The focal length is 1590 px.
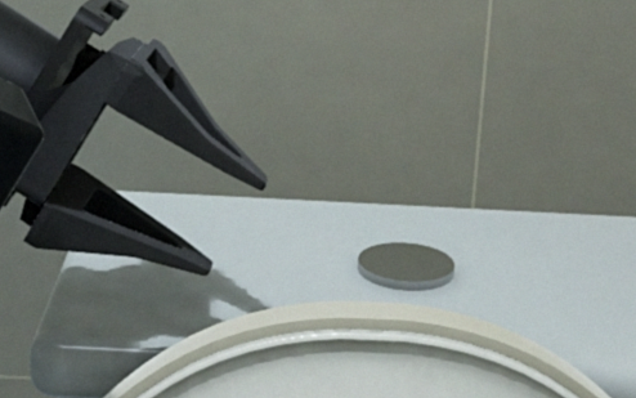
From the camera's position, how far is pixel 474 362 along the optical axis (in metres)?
0.64

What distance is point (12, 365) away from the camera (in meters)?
1.02

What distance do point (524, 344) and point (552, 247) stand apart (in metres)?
0.18

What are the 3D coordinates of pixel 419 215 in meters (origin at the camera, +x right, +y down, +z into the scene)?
(0.054, 0.009, 0.860)

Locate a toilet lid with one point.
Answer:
(491, 341)

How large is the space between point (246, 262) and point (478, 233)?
0.428ft

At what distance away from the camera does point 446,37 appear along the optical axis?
0.95 m

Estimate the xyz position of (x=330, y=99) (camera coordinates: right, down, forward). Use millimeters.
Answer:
(7, -60, 963)

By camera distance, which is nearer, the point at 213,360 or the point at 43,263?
the point at 213,360

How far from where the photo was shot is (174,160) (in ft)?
3.19

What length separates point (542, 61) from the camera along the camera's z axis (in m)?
0.96

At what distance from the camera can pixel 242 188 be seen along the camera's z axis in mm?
982

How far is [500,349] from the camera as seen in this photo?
64.5 cm

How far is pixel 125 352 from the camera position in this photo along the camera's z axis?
70.2 cm

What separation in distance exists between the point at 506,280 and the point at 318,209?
12.4 cm

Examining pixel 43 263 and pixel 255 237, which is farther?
pixel 43 263

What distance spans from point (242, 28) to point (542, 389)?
0.37 metres

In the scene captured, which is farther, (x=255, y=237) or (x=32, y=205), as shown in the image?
(x=255, y=237)
